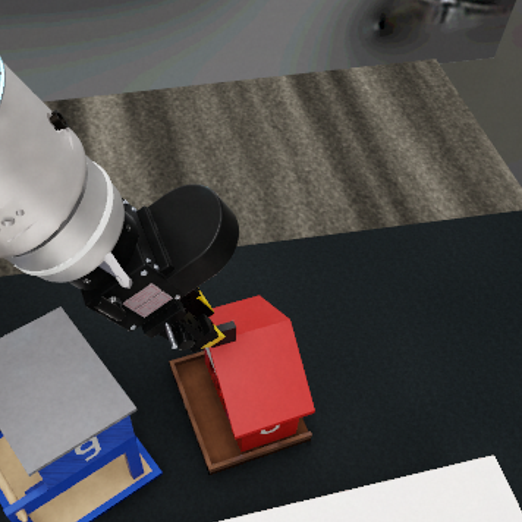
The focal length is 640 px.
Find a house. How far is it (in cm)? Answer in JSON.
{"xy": [239, 393], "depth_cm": 64.9}
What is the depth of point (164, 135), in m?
1.033
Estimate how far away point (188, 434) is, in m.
0.747
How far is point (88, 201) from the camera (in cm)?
40.4
